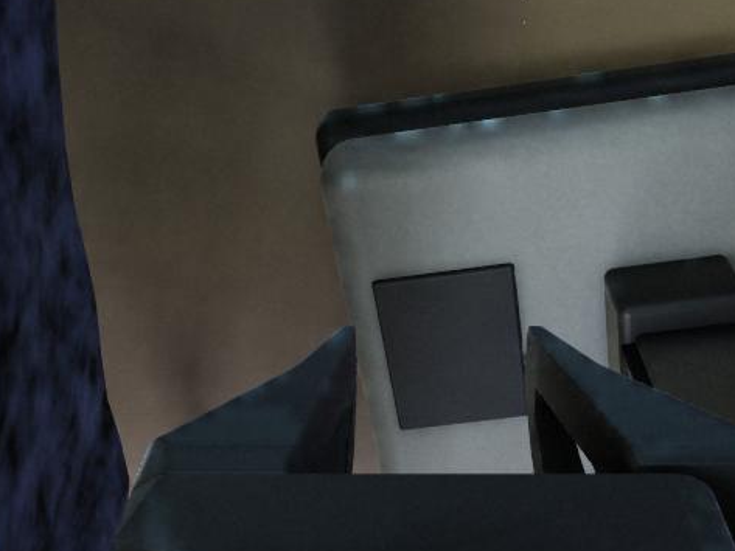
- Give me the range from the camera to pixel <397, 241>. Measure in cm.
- 94.4 cm
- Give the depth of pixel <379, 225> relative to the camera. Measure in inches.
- 36.9 in
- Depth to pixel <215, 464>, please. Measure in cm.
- 11.3 cm
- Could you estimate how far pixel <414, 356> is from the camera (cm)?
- 100.7 cm
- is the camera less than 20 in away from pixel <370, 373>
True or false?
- False
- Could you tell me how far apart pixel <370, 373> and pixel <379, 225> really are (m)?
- 0.190 m
